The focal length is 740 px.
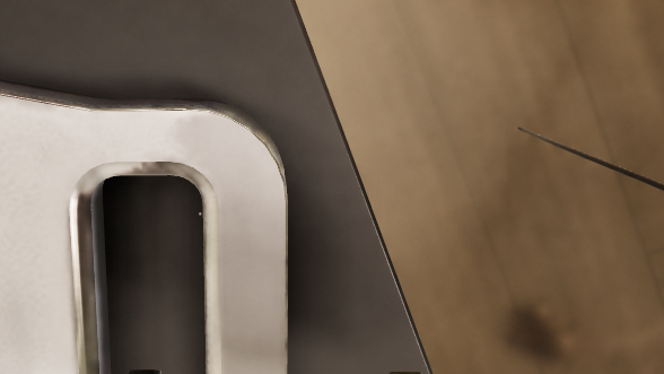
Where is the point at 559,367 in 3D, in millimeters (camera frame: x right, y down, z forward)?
(311, 249, 1063)

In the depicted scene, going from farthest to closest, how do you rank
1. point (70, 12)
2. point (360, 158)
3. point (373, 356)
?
1. point (360, 158)
2. point (373, 356)
3. point (70, 12)

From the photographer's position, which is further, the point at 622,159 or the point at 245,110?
the point at 622,159

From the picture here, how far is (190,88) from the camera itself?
7.18 inches

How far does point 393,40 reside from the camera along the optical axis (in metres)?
0.94

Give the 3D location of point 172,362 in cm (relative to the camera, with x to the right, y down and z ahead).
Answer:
(-4.3, 4.7, 19.8)

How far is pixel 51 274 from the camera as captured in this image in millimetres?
168

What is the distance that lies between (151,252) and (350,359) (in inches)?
2.40

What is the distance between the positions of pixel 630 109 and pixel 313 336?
88.8 centimetres

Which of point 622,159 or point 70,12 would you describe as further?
point 622,159

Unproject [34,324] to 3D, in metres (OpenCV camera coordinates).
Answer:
(-0.071, 0.033, 0.170)

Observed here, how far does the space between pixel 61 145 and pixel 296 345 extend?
0.08m

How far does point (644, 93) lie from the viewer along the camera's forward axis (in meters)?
0.99

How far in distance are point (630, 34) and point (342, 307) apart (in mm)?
881

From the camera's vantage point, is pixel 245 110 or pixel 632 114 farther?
pixel 632 114

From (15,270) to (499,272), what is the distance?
0.91 m

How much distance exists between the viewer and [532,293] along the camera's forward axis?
1035 millimetres

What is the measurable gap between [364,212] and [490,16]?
31.68 inches

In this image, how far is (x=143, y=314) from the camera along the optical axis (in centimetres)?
19.5

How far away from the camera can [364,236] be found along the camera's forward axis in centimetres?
19.5

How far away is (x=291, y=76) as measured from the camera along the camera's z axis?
18.4 cm

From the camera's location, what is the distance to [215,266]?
171 mm

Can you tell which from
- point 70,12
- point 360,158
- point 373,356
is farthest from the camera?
point 360,158
